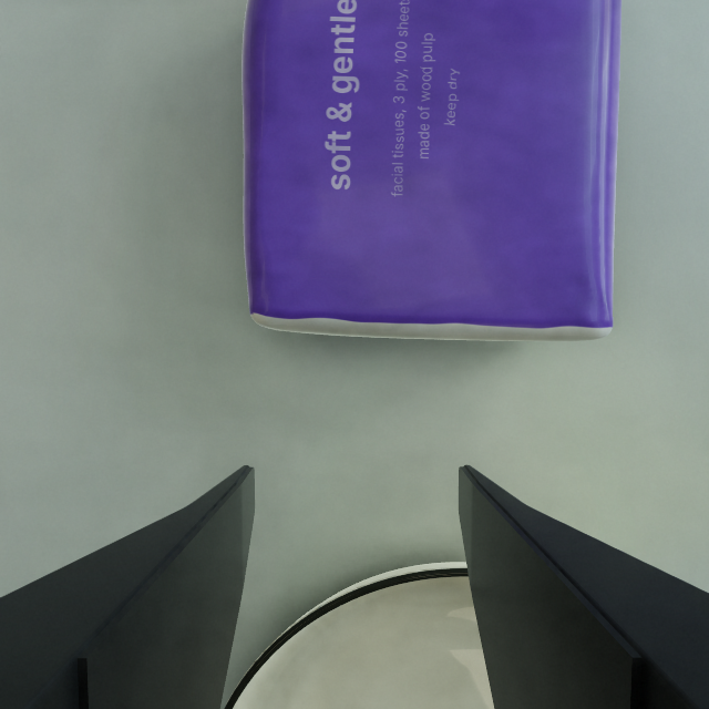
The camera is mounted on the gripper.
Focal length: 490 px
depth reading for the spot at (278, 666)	0.183 meters
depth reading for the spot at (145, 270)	0.191 meters
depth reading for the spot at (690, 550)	0.192 meters
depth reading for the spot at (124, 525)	0.198 meters
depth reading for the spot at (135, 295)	0.192 meters
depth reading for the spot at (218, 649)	0.092 meters
